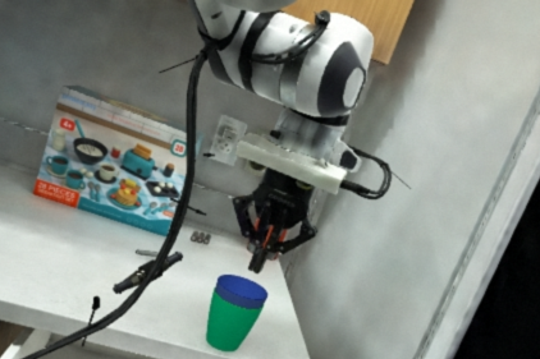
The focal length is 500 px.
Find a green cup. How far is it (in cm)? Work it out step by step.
Pixel: (228, 334)
Edges: (208, 314), (249, 331)
Size in the image = √((249 - 208)² + (331 - 314)²) = 44 px
Real size ≈ 6.4 cm
Depth = focal length · real size / size in the image = 500 · 6.4 / 44 = 72.7 cm
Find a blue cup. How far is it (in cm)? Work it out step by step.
Pixel: (241, 298)
Edges: (216, 283), (265, 300)
Size in the image = √((265 - 216)² + (300 - 283)²) = 52 px
Real size ≈ 7.4 cm
Depth = focal length · real size / size in the image = 500 · 7.4 / 52 = 71.2 cm
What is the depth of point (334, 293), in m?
1.019
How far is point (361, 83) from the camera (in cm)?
60.5
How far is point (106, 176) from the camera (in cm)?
106.1
